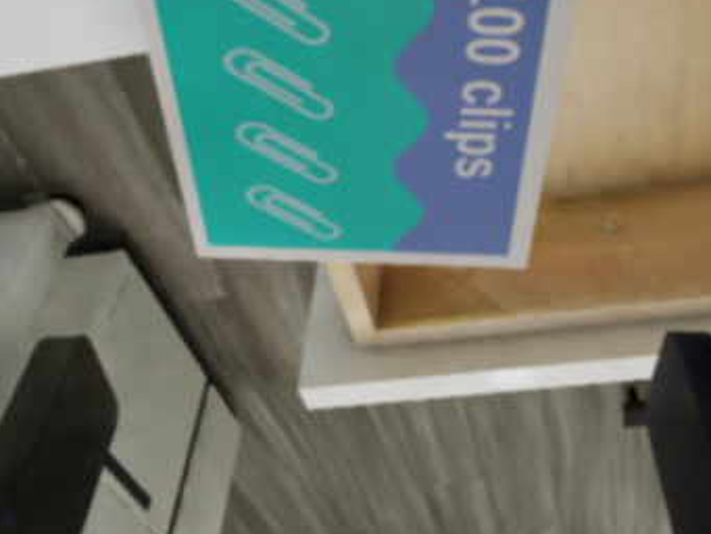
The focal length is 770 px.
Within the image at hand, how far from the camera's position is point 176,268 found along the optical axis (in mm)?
1551

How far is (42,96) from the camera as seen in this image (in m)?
1.279

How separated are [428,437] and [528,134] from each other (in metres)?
1.861

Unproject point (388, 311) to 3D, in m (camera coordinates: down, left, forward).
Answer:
(0.023, -0.017, 0.397)

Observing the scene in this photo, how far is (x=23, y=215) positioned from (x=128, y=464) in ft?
1.517

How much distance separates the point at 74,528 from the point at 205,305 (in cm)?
153.8

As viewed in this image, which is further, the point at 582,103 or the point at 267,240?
the point at 582,103

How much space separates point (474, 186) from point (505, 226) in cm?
1.2

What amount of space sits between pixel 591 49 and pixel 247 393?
5.207ft

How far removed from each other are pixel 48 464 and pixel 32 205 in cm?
146.4

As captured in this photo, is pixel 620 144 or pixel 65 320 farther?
pixel 65 320

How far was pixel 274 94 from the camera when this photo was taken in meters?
0.136

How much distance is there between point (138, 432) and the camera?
1408 millimetres

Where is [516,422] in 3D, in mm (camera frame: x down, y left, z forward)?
(378, -391, 1864)

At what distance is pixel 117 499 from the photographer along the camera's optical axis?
1322mm

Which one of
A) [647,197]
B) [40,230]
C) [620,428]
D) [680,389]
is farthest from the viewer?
[620,428]

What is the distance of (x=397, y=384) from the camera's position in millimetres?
385

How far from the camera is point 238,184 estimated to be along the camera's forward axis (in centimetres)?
15.1

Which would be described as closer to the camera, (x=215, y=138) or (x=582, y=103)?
(x=215, y=138)

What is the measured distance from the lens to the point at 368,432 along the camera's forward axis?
1940 millimetres

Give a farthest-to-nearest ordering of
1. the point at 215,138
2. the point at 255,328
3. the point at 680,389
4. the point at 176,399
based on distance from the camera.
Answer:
the point at 255,328
the point at 176,399
the point at 215,138
the point at 680,389

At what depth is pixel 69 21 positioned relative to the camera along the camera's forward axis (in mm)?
193

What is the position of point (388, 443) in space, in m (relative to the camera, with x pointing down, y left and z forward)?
(0.446, -0.086, 1.969)
